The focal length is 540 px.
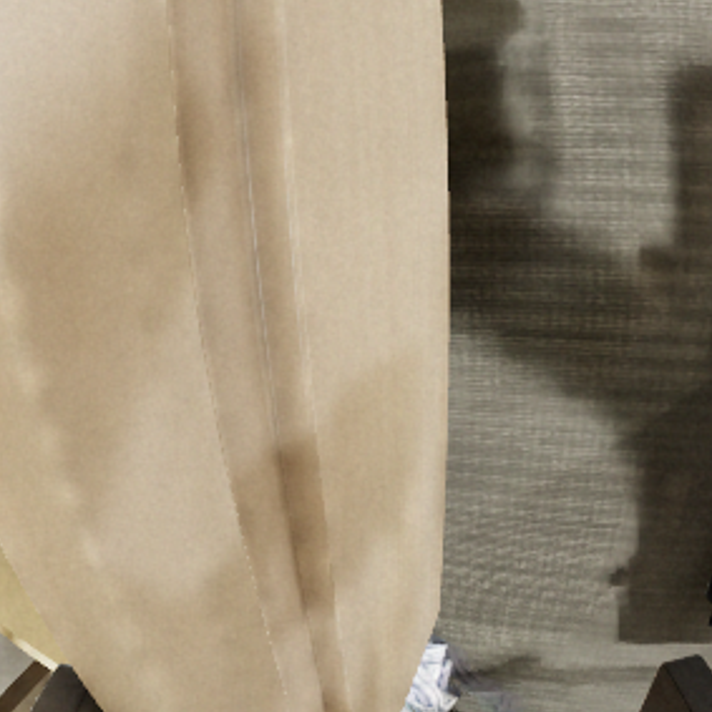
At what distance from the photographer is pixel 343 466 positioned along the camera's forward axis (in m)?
0.091

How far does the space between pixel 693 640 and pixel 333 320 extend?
1.095 metres

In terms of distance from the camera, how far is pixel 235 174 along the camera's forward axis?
0.213 feet

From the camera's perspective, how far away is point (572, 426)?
0.720m

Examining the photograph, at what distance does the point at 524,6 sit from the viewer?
52.6cm

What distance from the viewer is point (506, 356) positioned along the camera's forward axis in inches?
28.18

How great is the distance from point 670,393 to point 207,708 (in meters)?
0.739

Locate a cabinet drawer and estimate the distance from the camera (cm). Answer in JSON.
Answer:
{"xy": [192, 46], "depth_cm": 5.3}

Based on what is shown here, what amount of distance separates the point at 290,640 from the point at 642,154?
0.643 meters

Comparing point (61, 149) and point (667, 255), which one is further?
point (667, 255)

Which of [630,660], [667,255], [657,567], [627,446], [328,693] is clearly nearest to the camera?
[328,693]

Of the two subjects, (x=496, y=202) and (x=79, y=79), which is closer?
(x=79, y=79)

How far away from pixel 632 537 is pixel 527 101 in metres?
0.660

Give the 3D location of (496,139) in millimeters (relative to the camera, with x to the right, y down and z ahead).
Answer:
(170, -262, 607)

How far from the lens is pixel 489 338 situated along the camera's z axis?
0.715 meters

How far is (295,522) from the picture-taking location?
0.290ft

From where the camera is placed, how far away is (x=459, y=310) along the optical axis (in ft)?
2.347

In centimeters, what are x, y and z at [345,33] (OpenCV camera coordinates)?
(-0.2, -5.0, 7.4)
